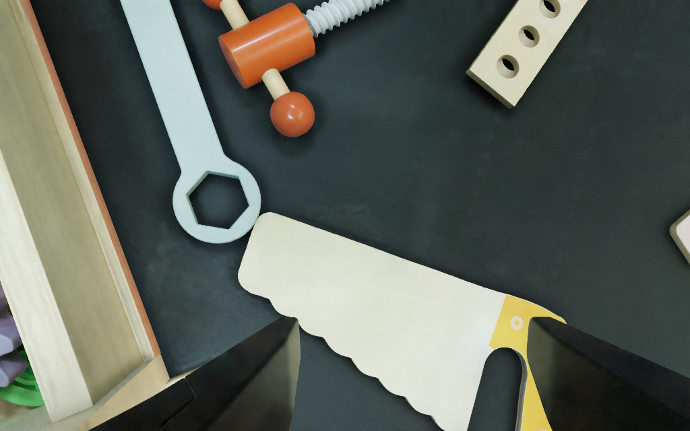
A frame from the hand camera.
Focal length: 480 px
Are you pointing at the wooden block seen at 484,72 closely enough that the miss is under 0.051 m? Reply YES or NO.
NO
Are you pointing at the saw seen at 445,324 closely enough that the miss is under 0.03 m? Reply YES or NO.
NO
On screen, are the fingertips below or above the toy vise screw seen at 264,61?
below
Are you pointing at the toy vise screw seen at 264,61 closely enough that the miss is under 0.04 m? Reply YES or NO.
NO
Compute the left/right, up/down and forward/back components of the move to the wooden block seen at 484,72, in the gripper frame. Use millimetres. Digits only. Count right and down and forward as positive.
(47, -61, 153)
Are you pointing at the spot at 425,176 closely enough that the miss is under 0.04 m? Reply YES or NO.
YES
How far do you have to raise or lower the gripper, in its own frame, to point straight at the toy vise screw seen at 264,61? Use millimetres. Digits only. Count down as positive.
-64
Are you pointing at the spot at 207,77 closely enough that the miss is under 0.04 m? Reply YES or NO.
NO
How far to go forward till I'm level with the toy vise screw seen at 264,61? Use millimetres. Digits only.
118
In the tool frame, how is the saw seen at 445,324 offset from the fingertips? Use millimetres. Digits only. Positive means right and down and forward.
(28, 56, 112)
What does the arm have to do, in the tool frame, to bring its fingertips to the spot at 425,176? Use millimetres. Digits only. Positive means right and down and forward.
(18, -11, 140)
